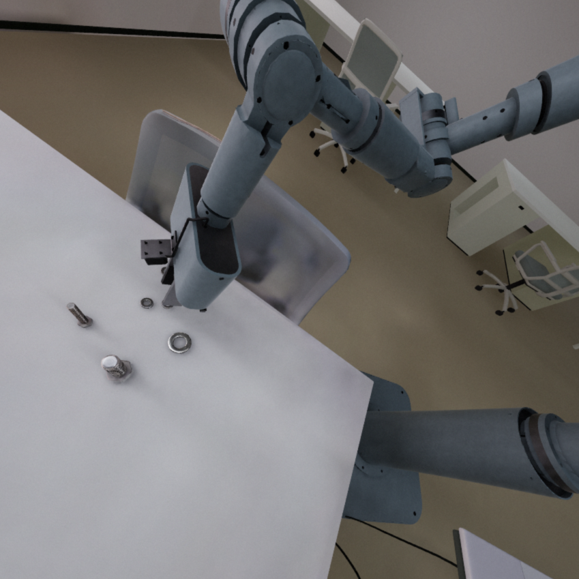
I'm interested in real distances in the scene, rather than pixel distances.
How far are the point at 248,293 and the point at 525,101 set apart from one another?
50.4 centimetres

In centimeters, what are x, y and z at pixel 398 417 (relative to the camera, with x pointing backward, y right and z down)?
(-67.9, 34.6, 42.5)

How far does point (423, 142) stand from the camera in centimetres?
38.1

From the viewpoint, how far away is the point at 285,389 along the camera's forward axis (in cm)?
40.1

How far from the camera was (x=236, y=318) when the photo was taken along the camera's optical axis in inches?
17.09

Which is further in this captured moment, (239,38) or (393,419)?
(393,419)

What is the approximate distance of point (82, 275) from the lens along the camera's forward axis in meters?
0.356

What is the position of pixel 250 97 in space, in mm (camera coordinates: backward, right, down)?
(-173, -29, -132)

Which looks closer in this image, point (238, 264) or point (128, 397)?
point (238, 264)

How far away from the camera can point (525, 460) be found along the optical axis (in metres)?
0.407

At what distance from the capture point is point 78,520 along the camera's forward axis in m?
0.217

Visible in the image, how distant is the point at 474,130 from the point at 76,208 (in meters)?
0.680

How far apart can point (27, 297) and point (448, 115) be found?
71.3 cm

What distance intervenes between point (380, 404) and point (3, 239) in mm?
1169

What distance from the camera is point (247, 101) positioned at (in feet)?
0.577

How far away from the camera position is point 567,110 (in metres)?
0.334

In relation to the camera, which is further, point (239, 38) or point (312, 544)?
point (312, 544)
